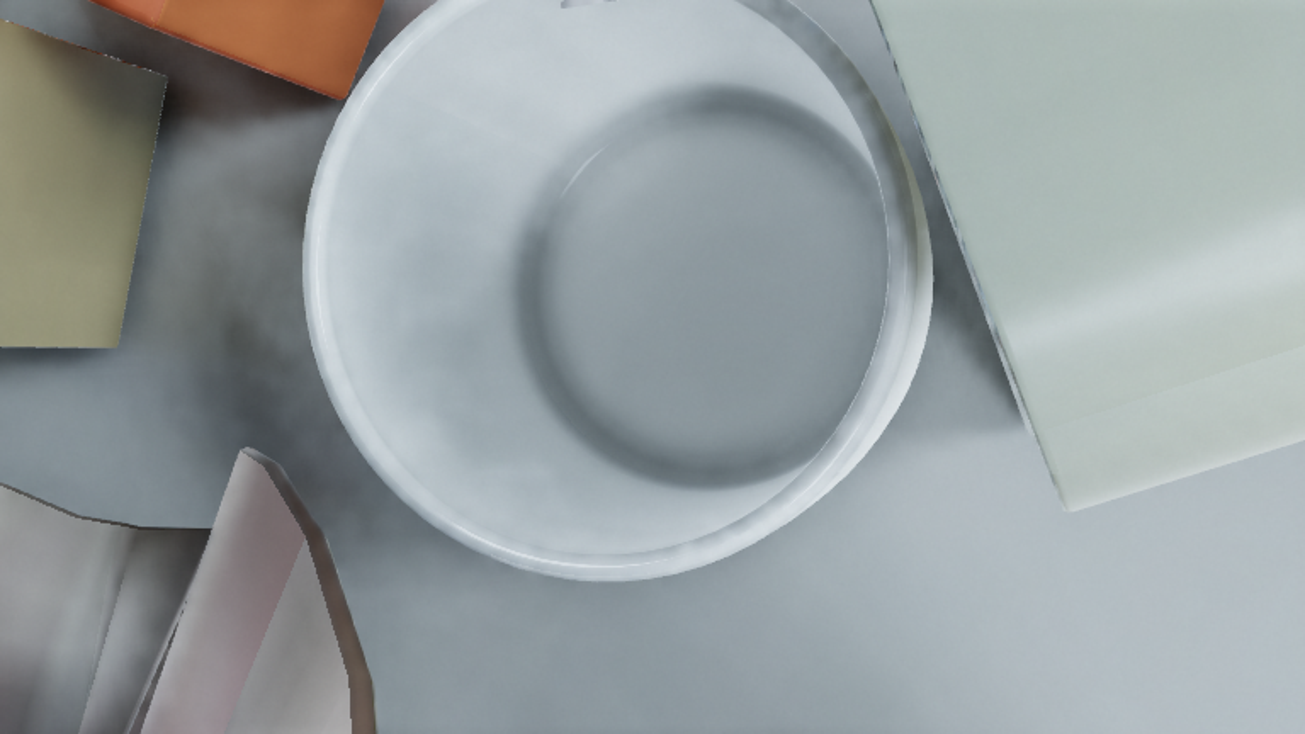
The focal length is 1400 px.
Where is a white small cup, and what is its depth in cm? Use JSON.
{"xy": [559, 194], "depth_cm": 18.7}
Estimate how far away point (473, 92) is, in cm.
15.1
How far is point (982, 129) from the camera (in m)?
0.067
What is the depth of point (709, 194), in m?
0.183
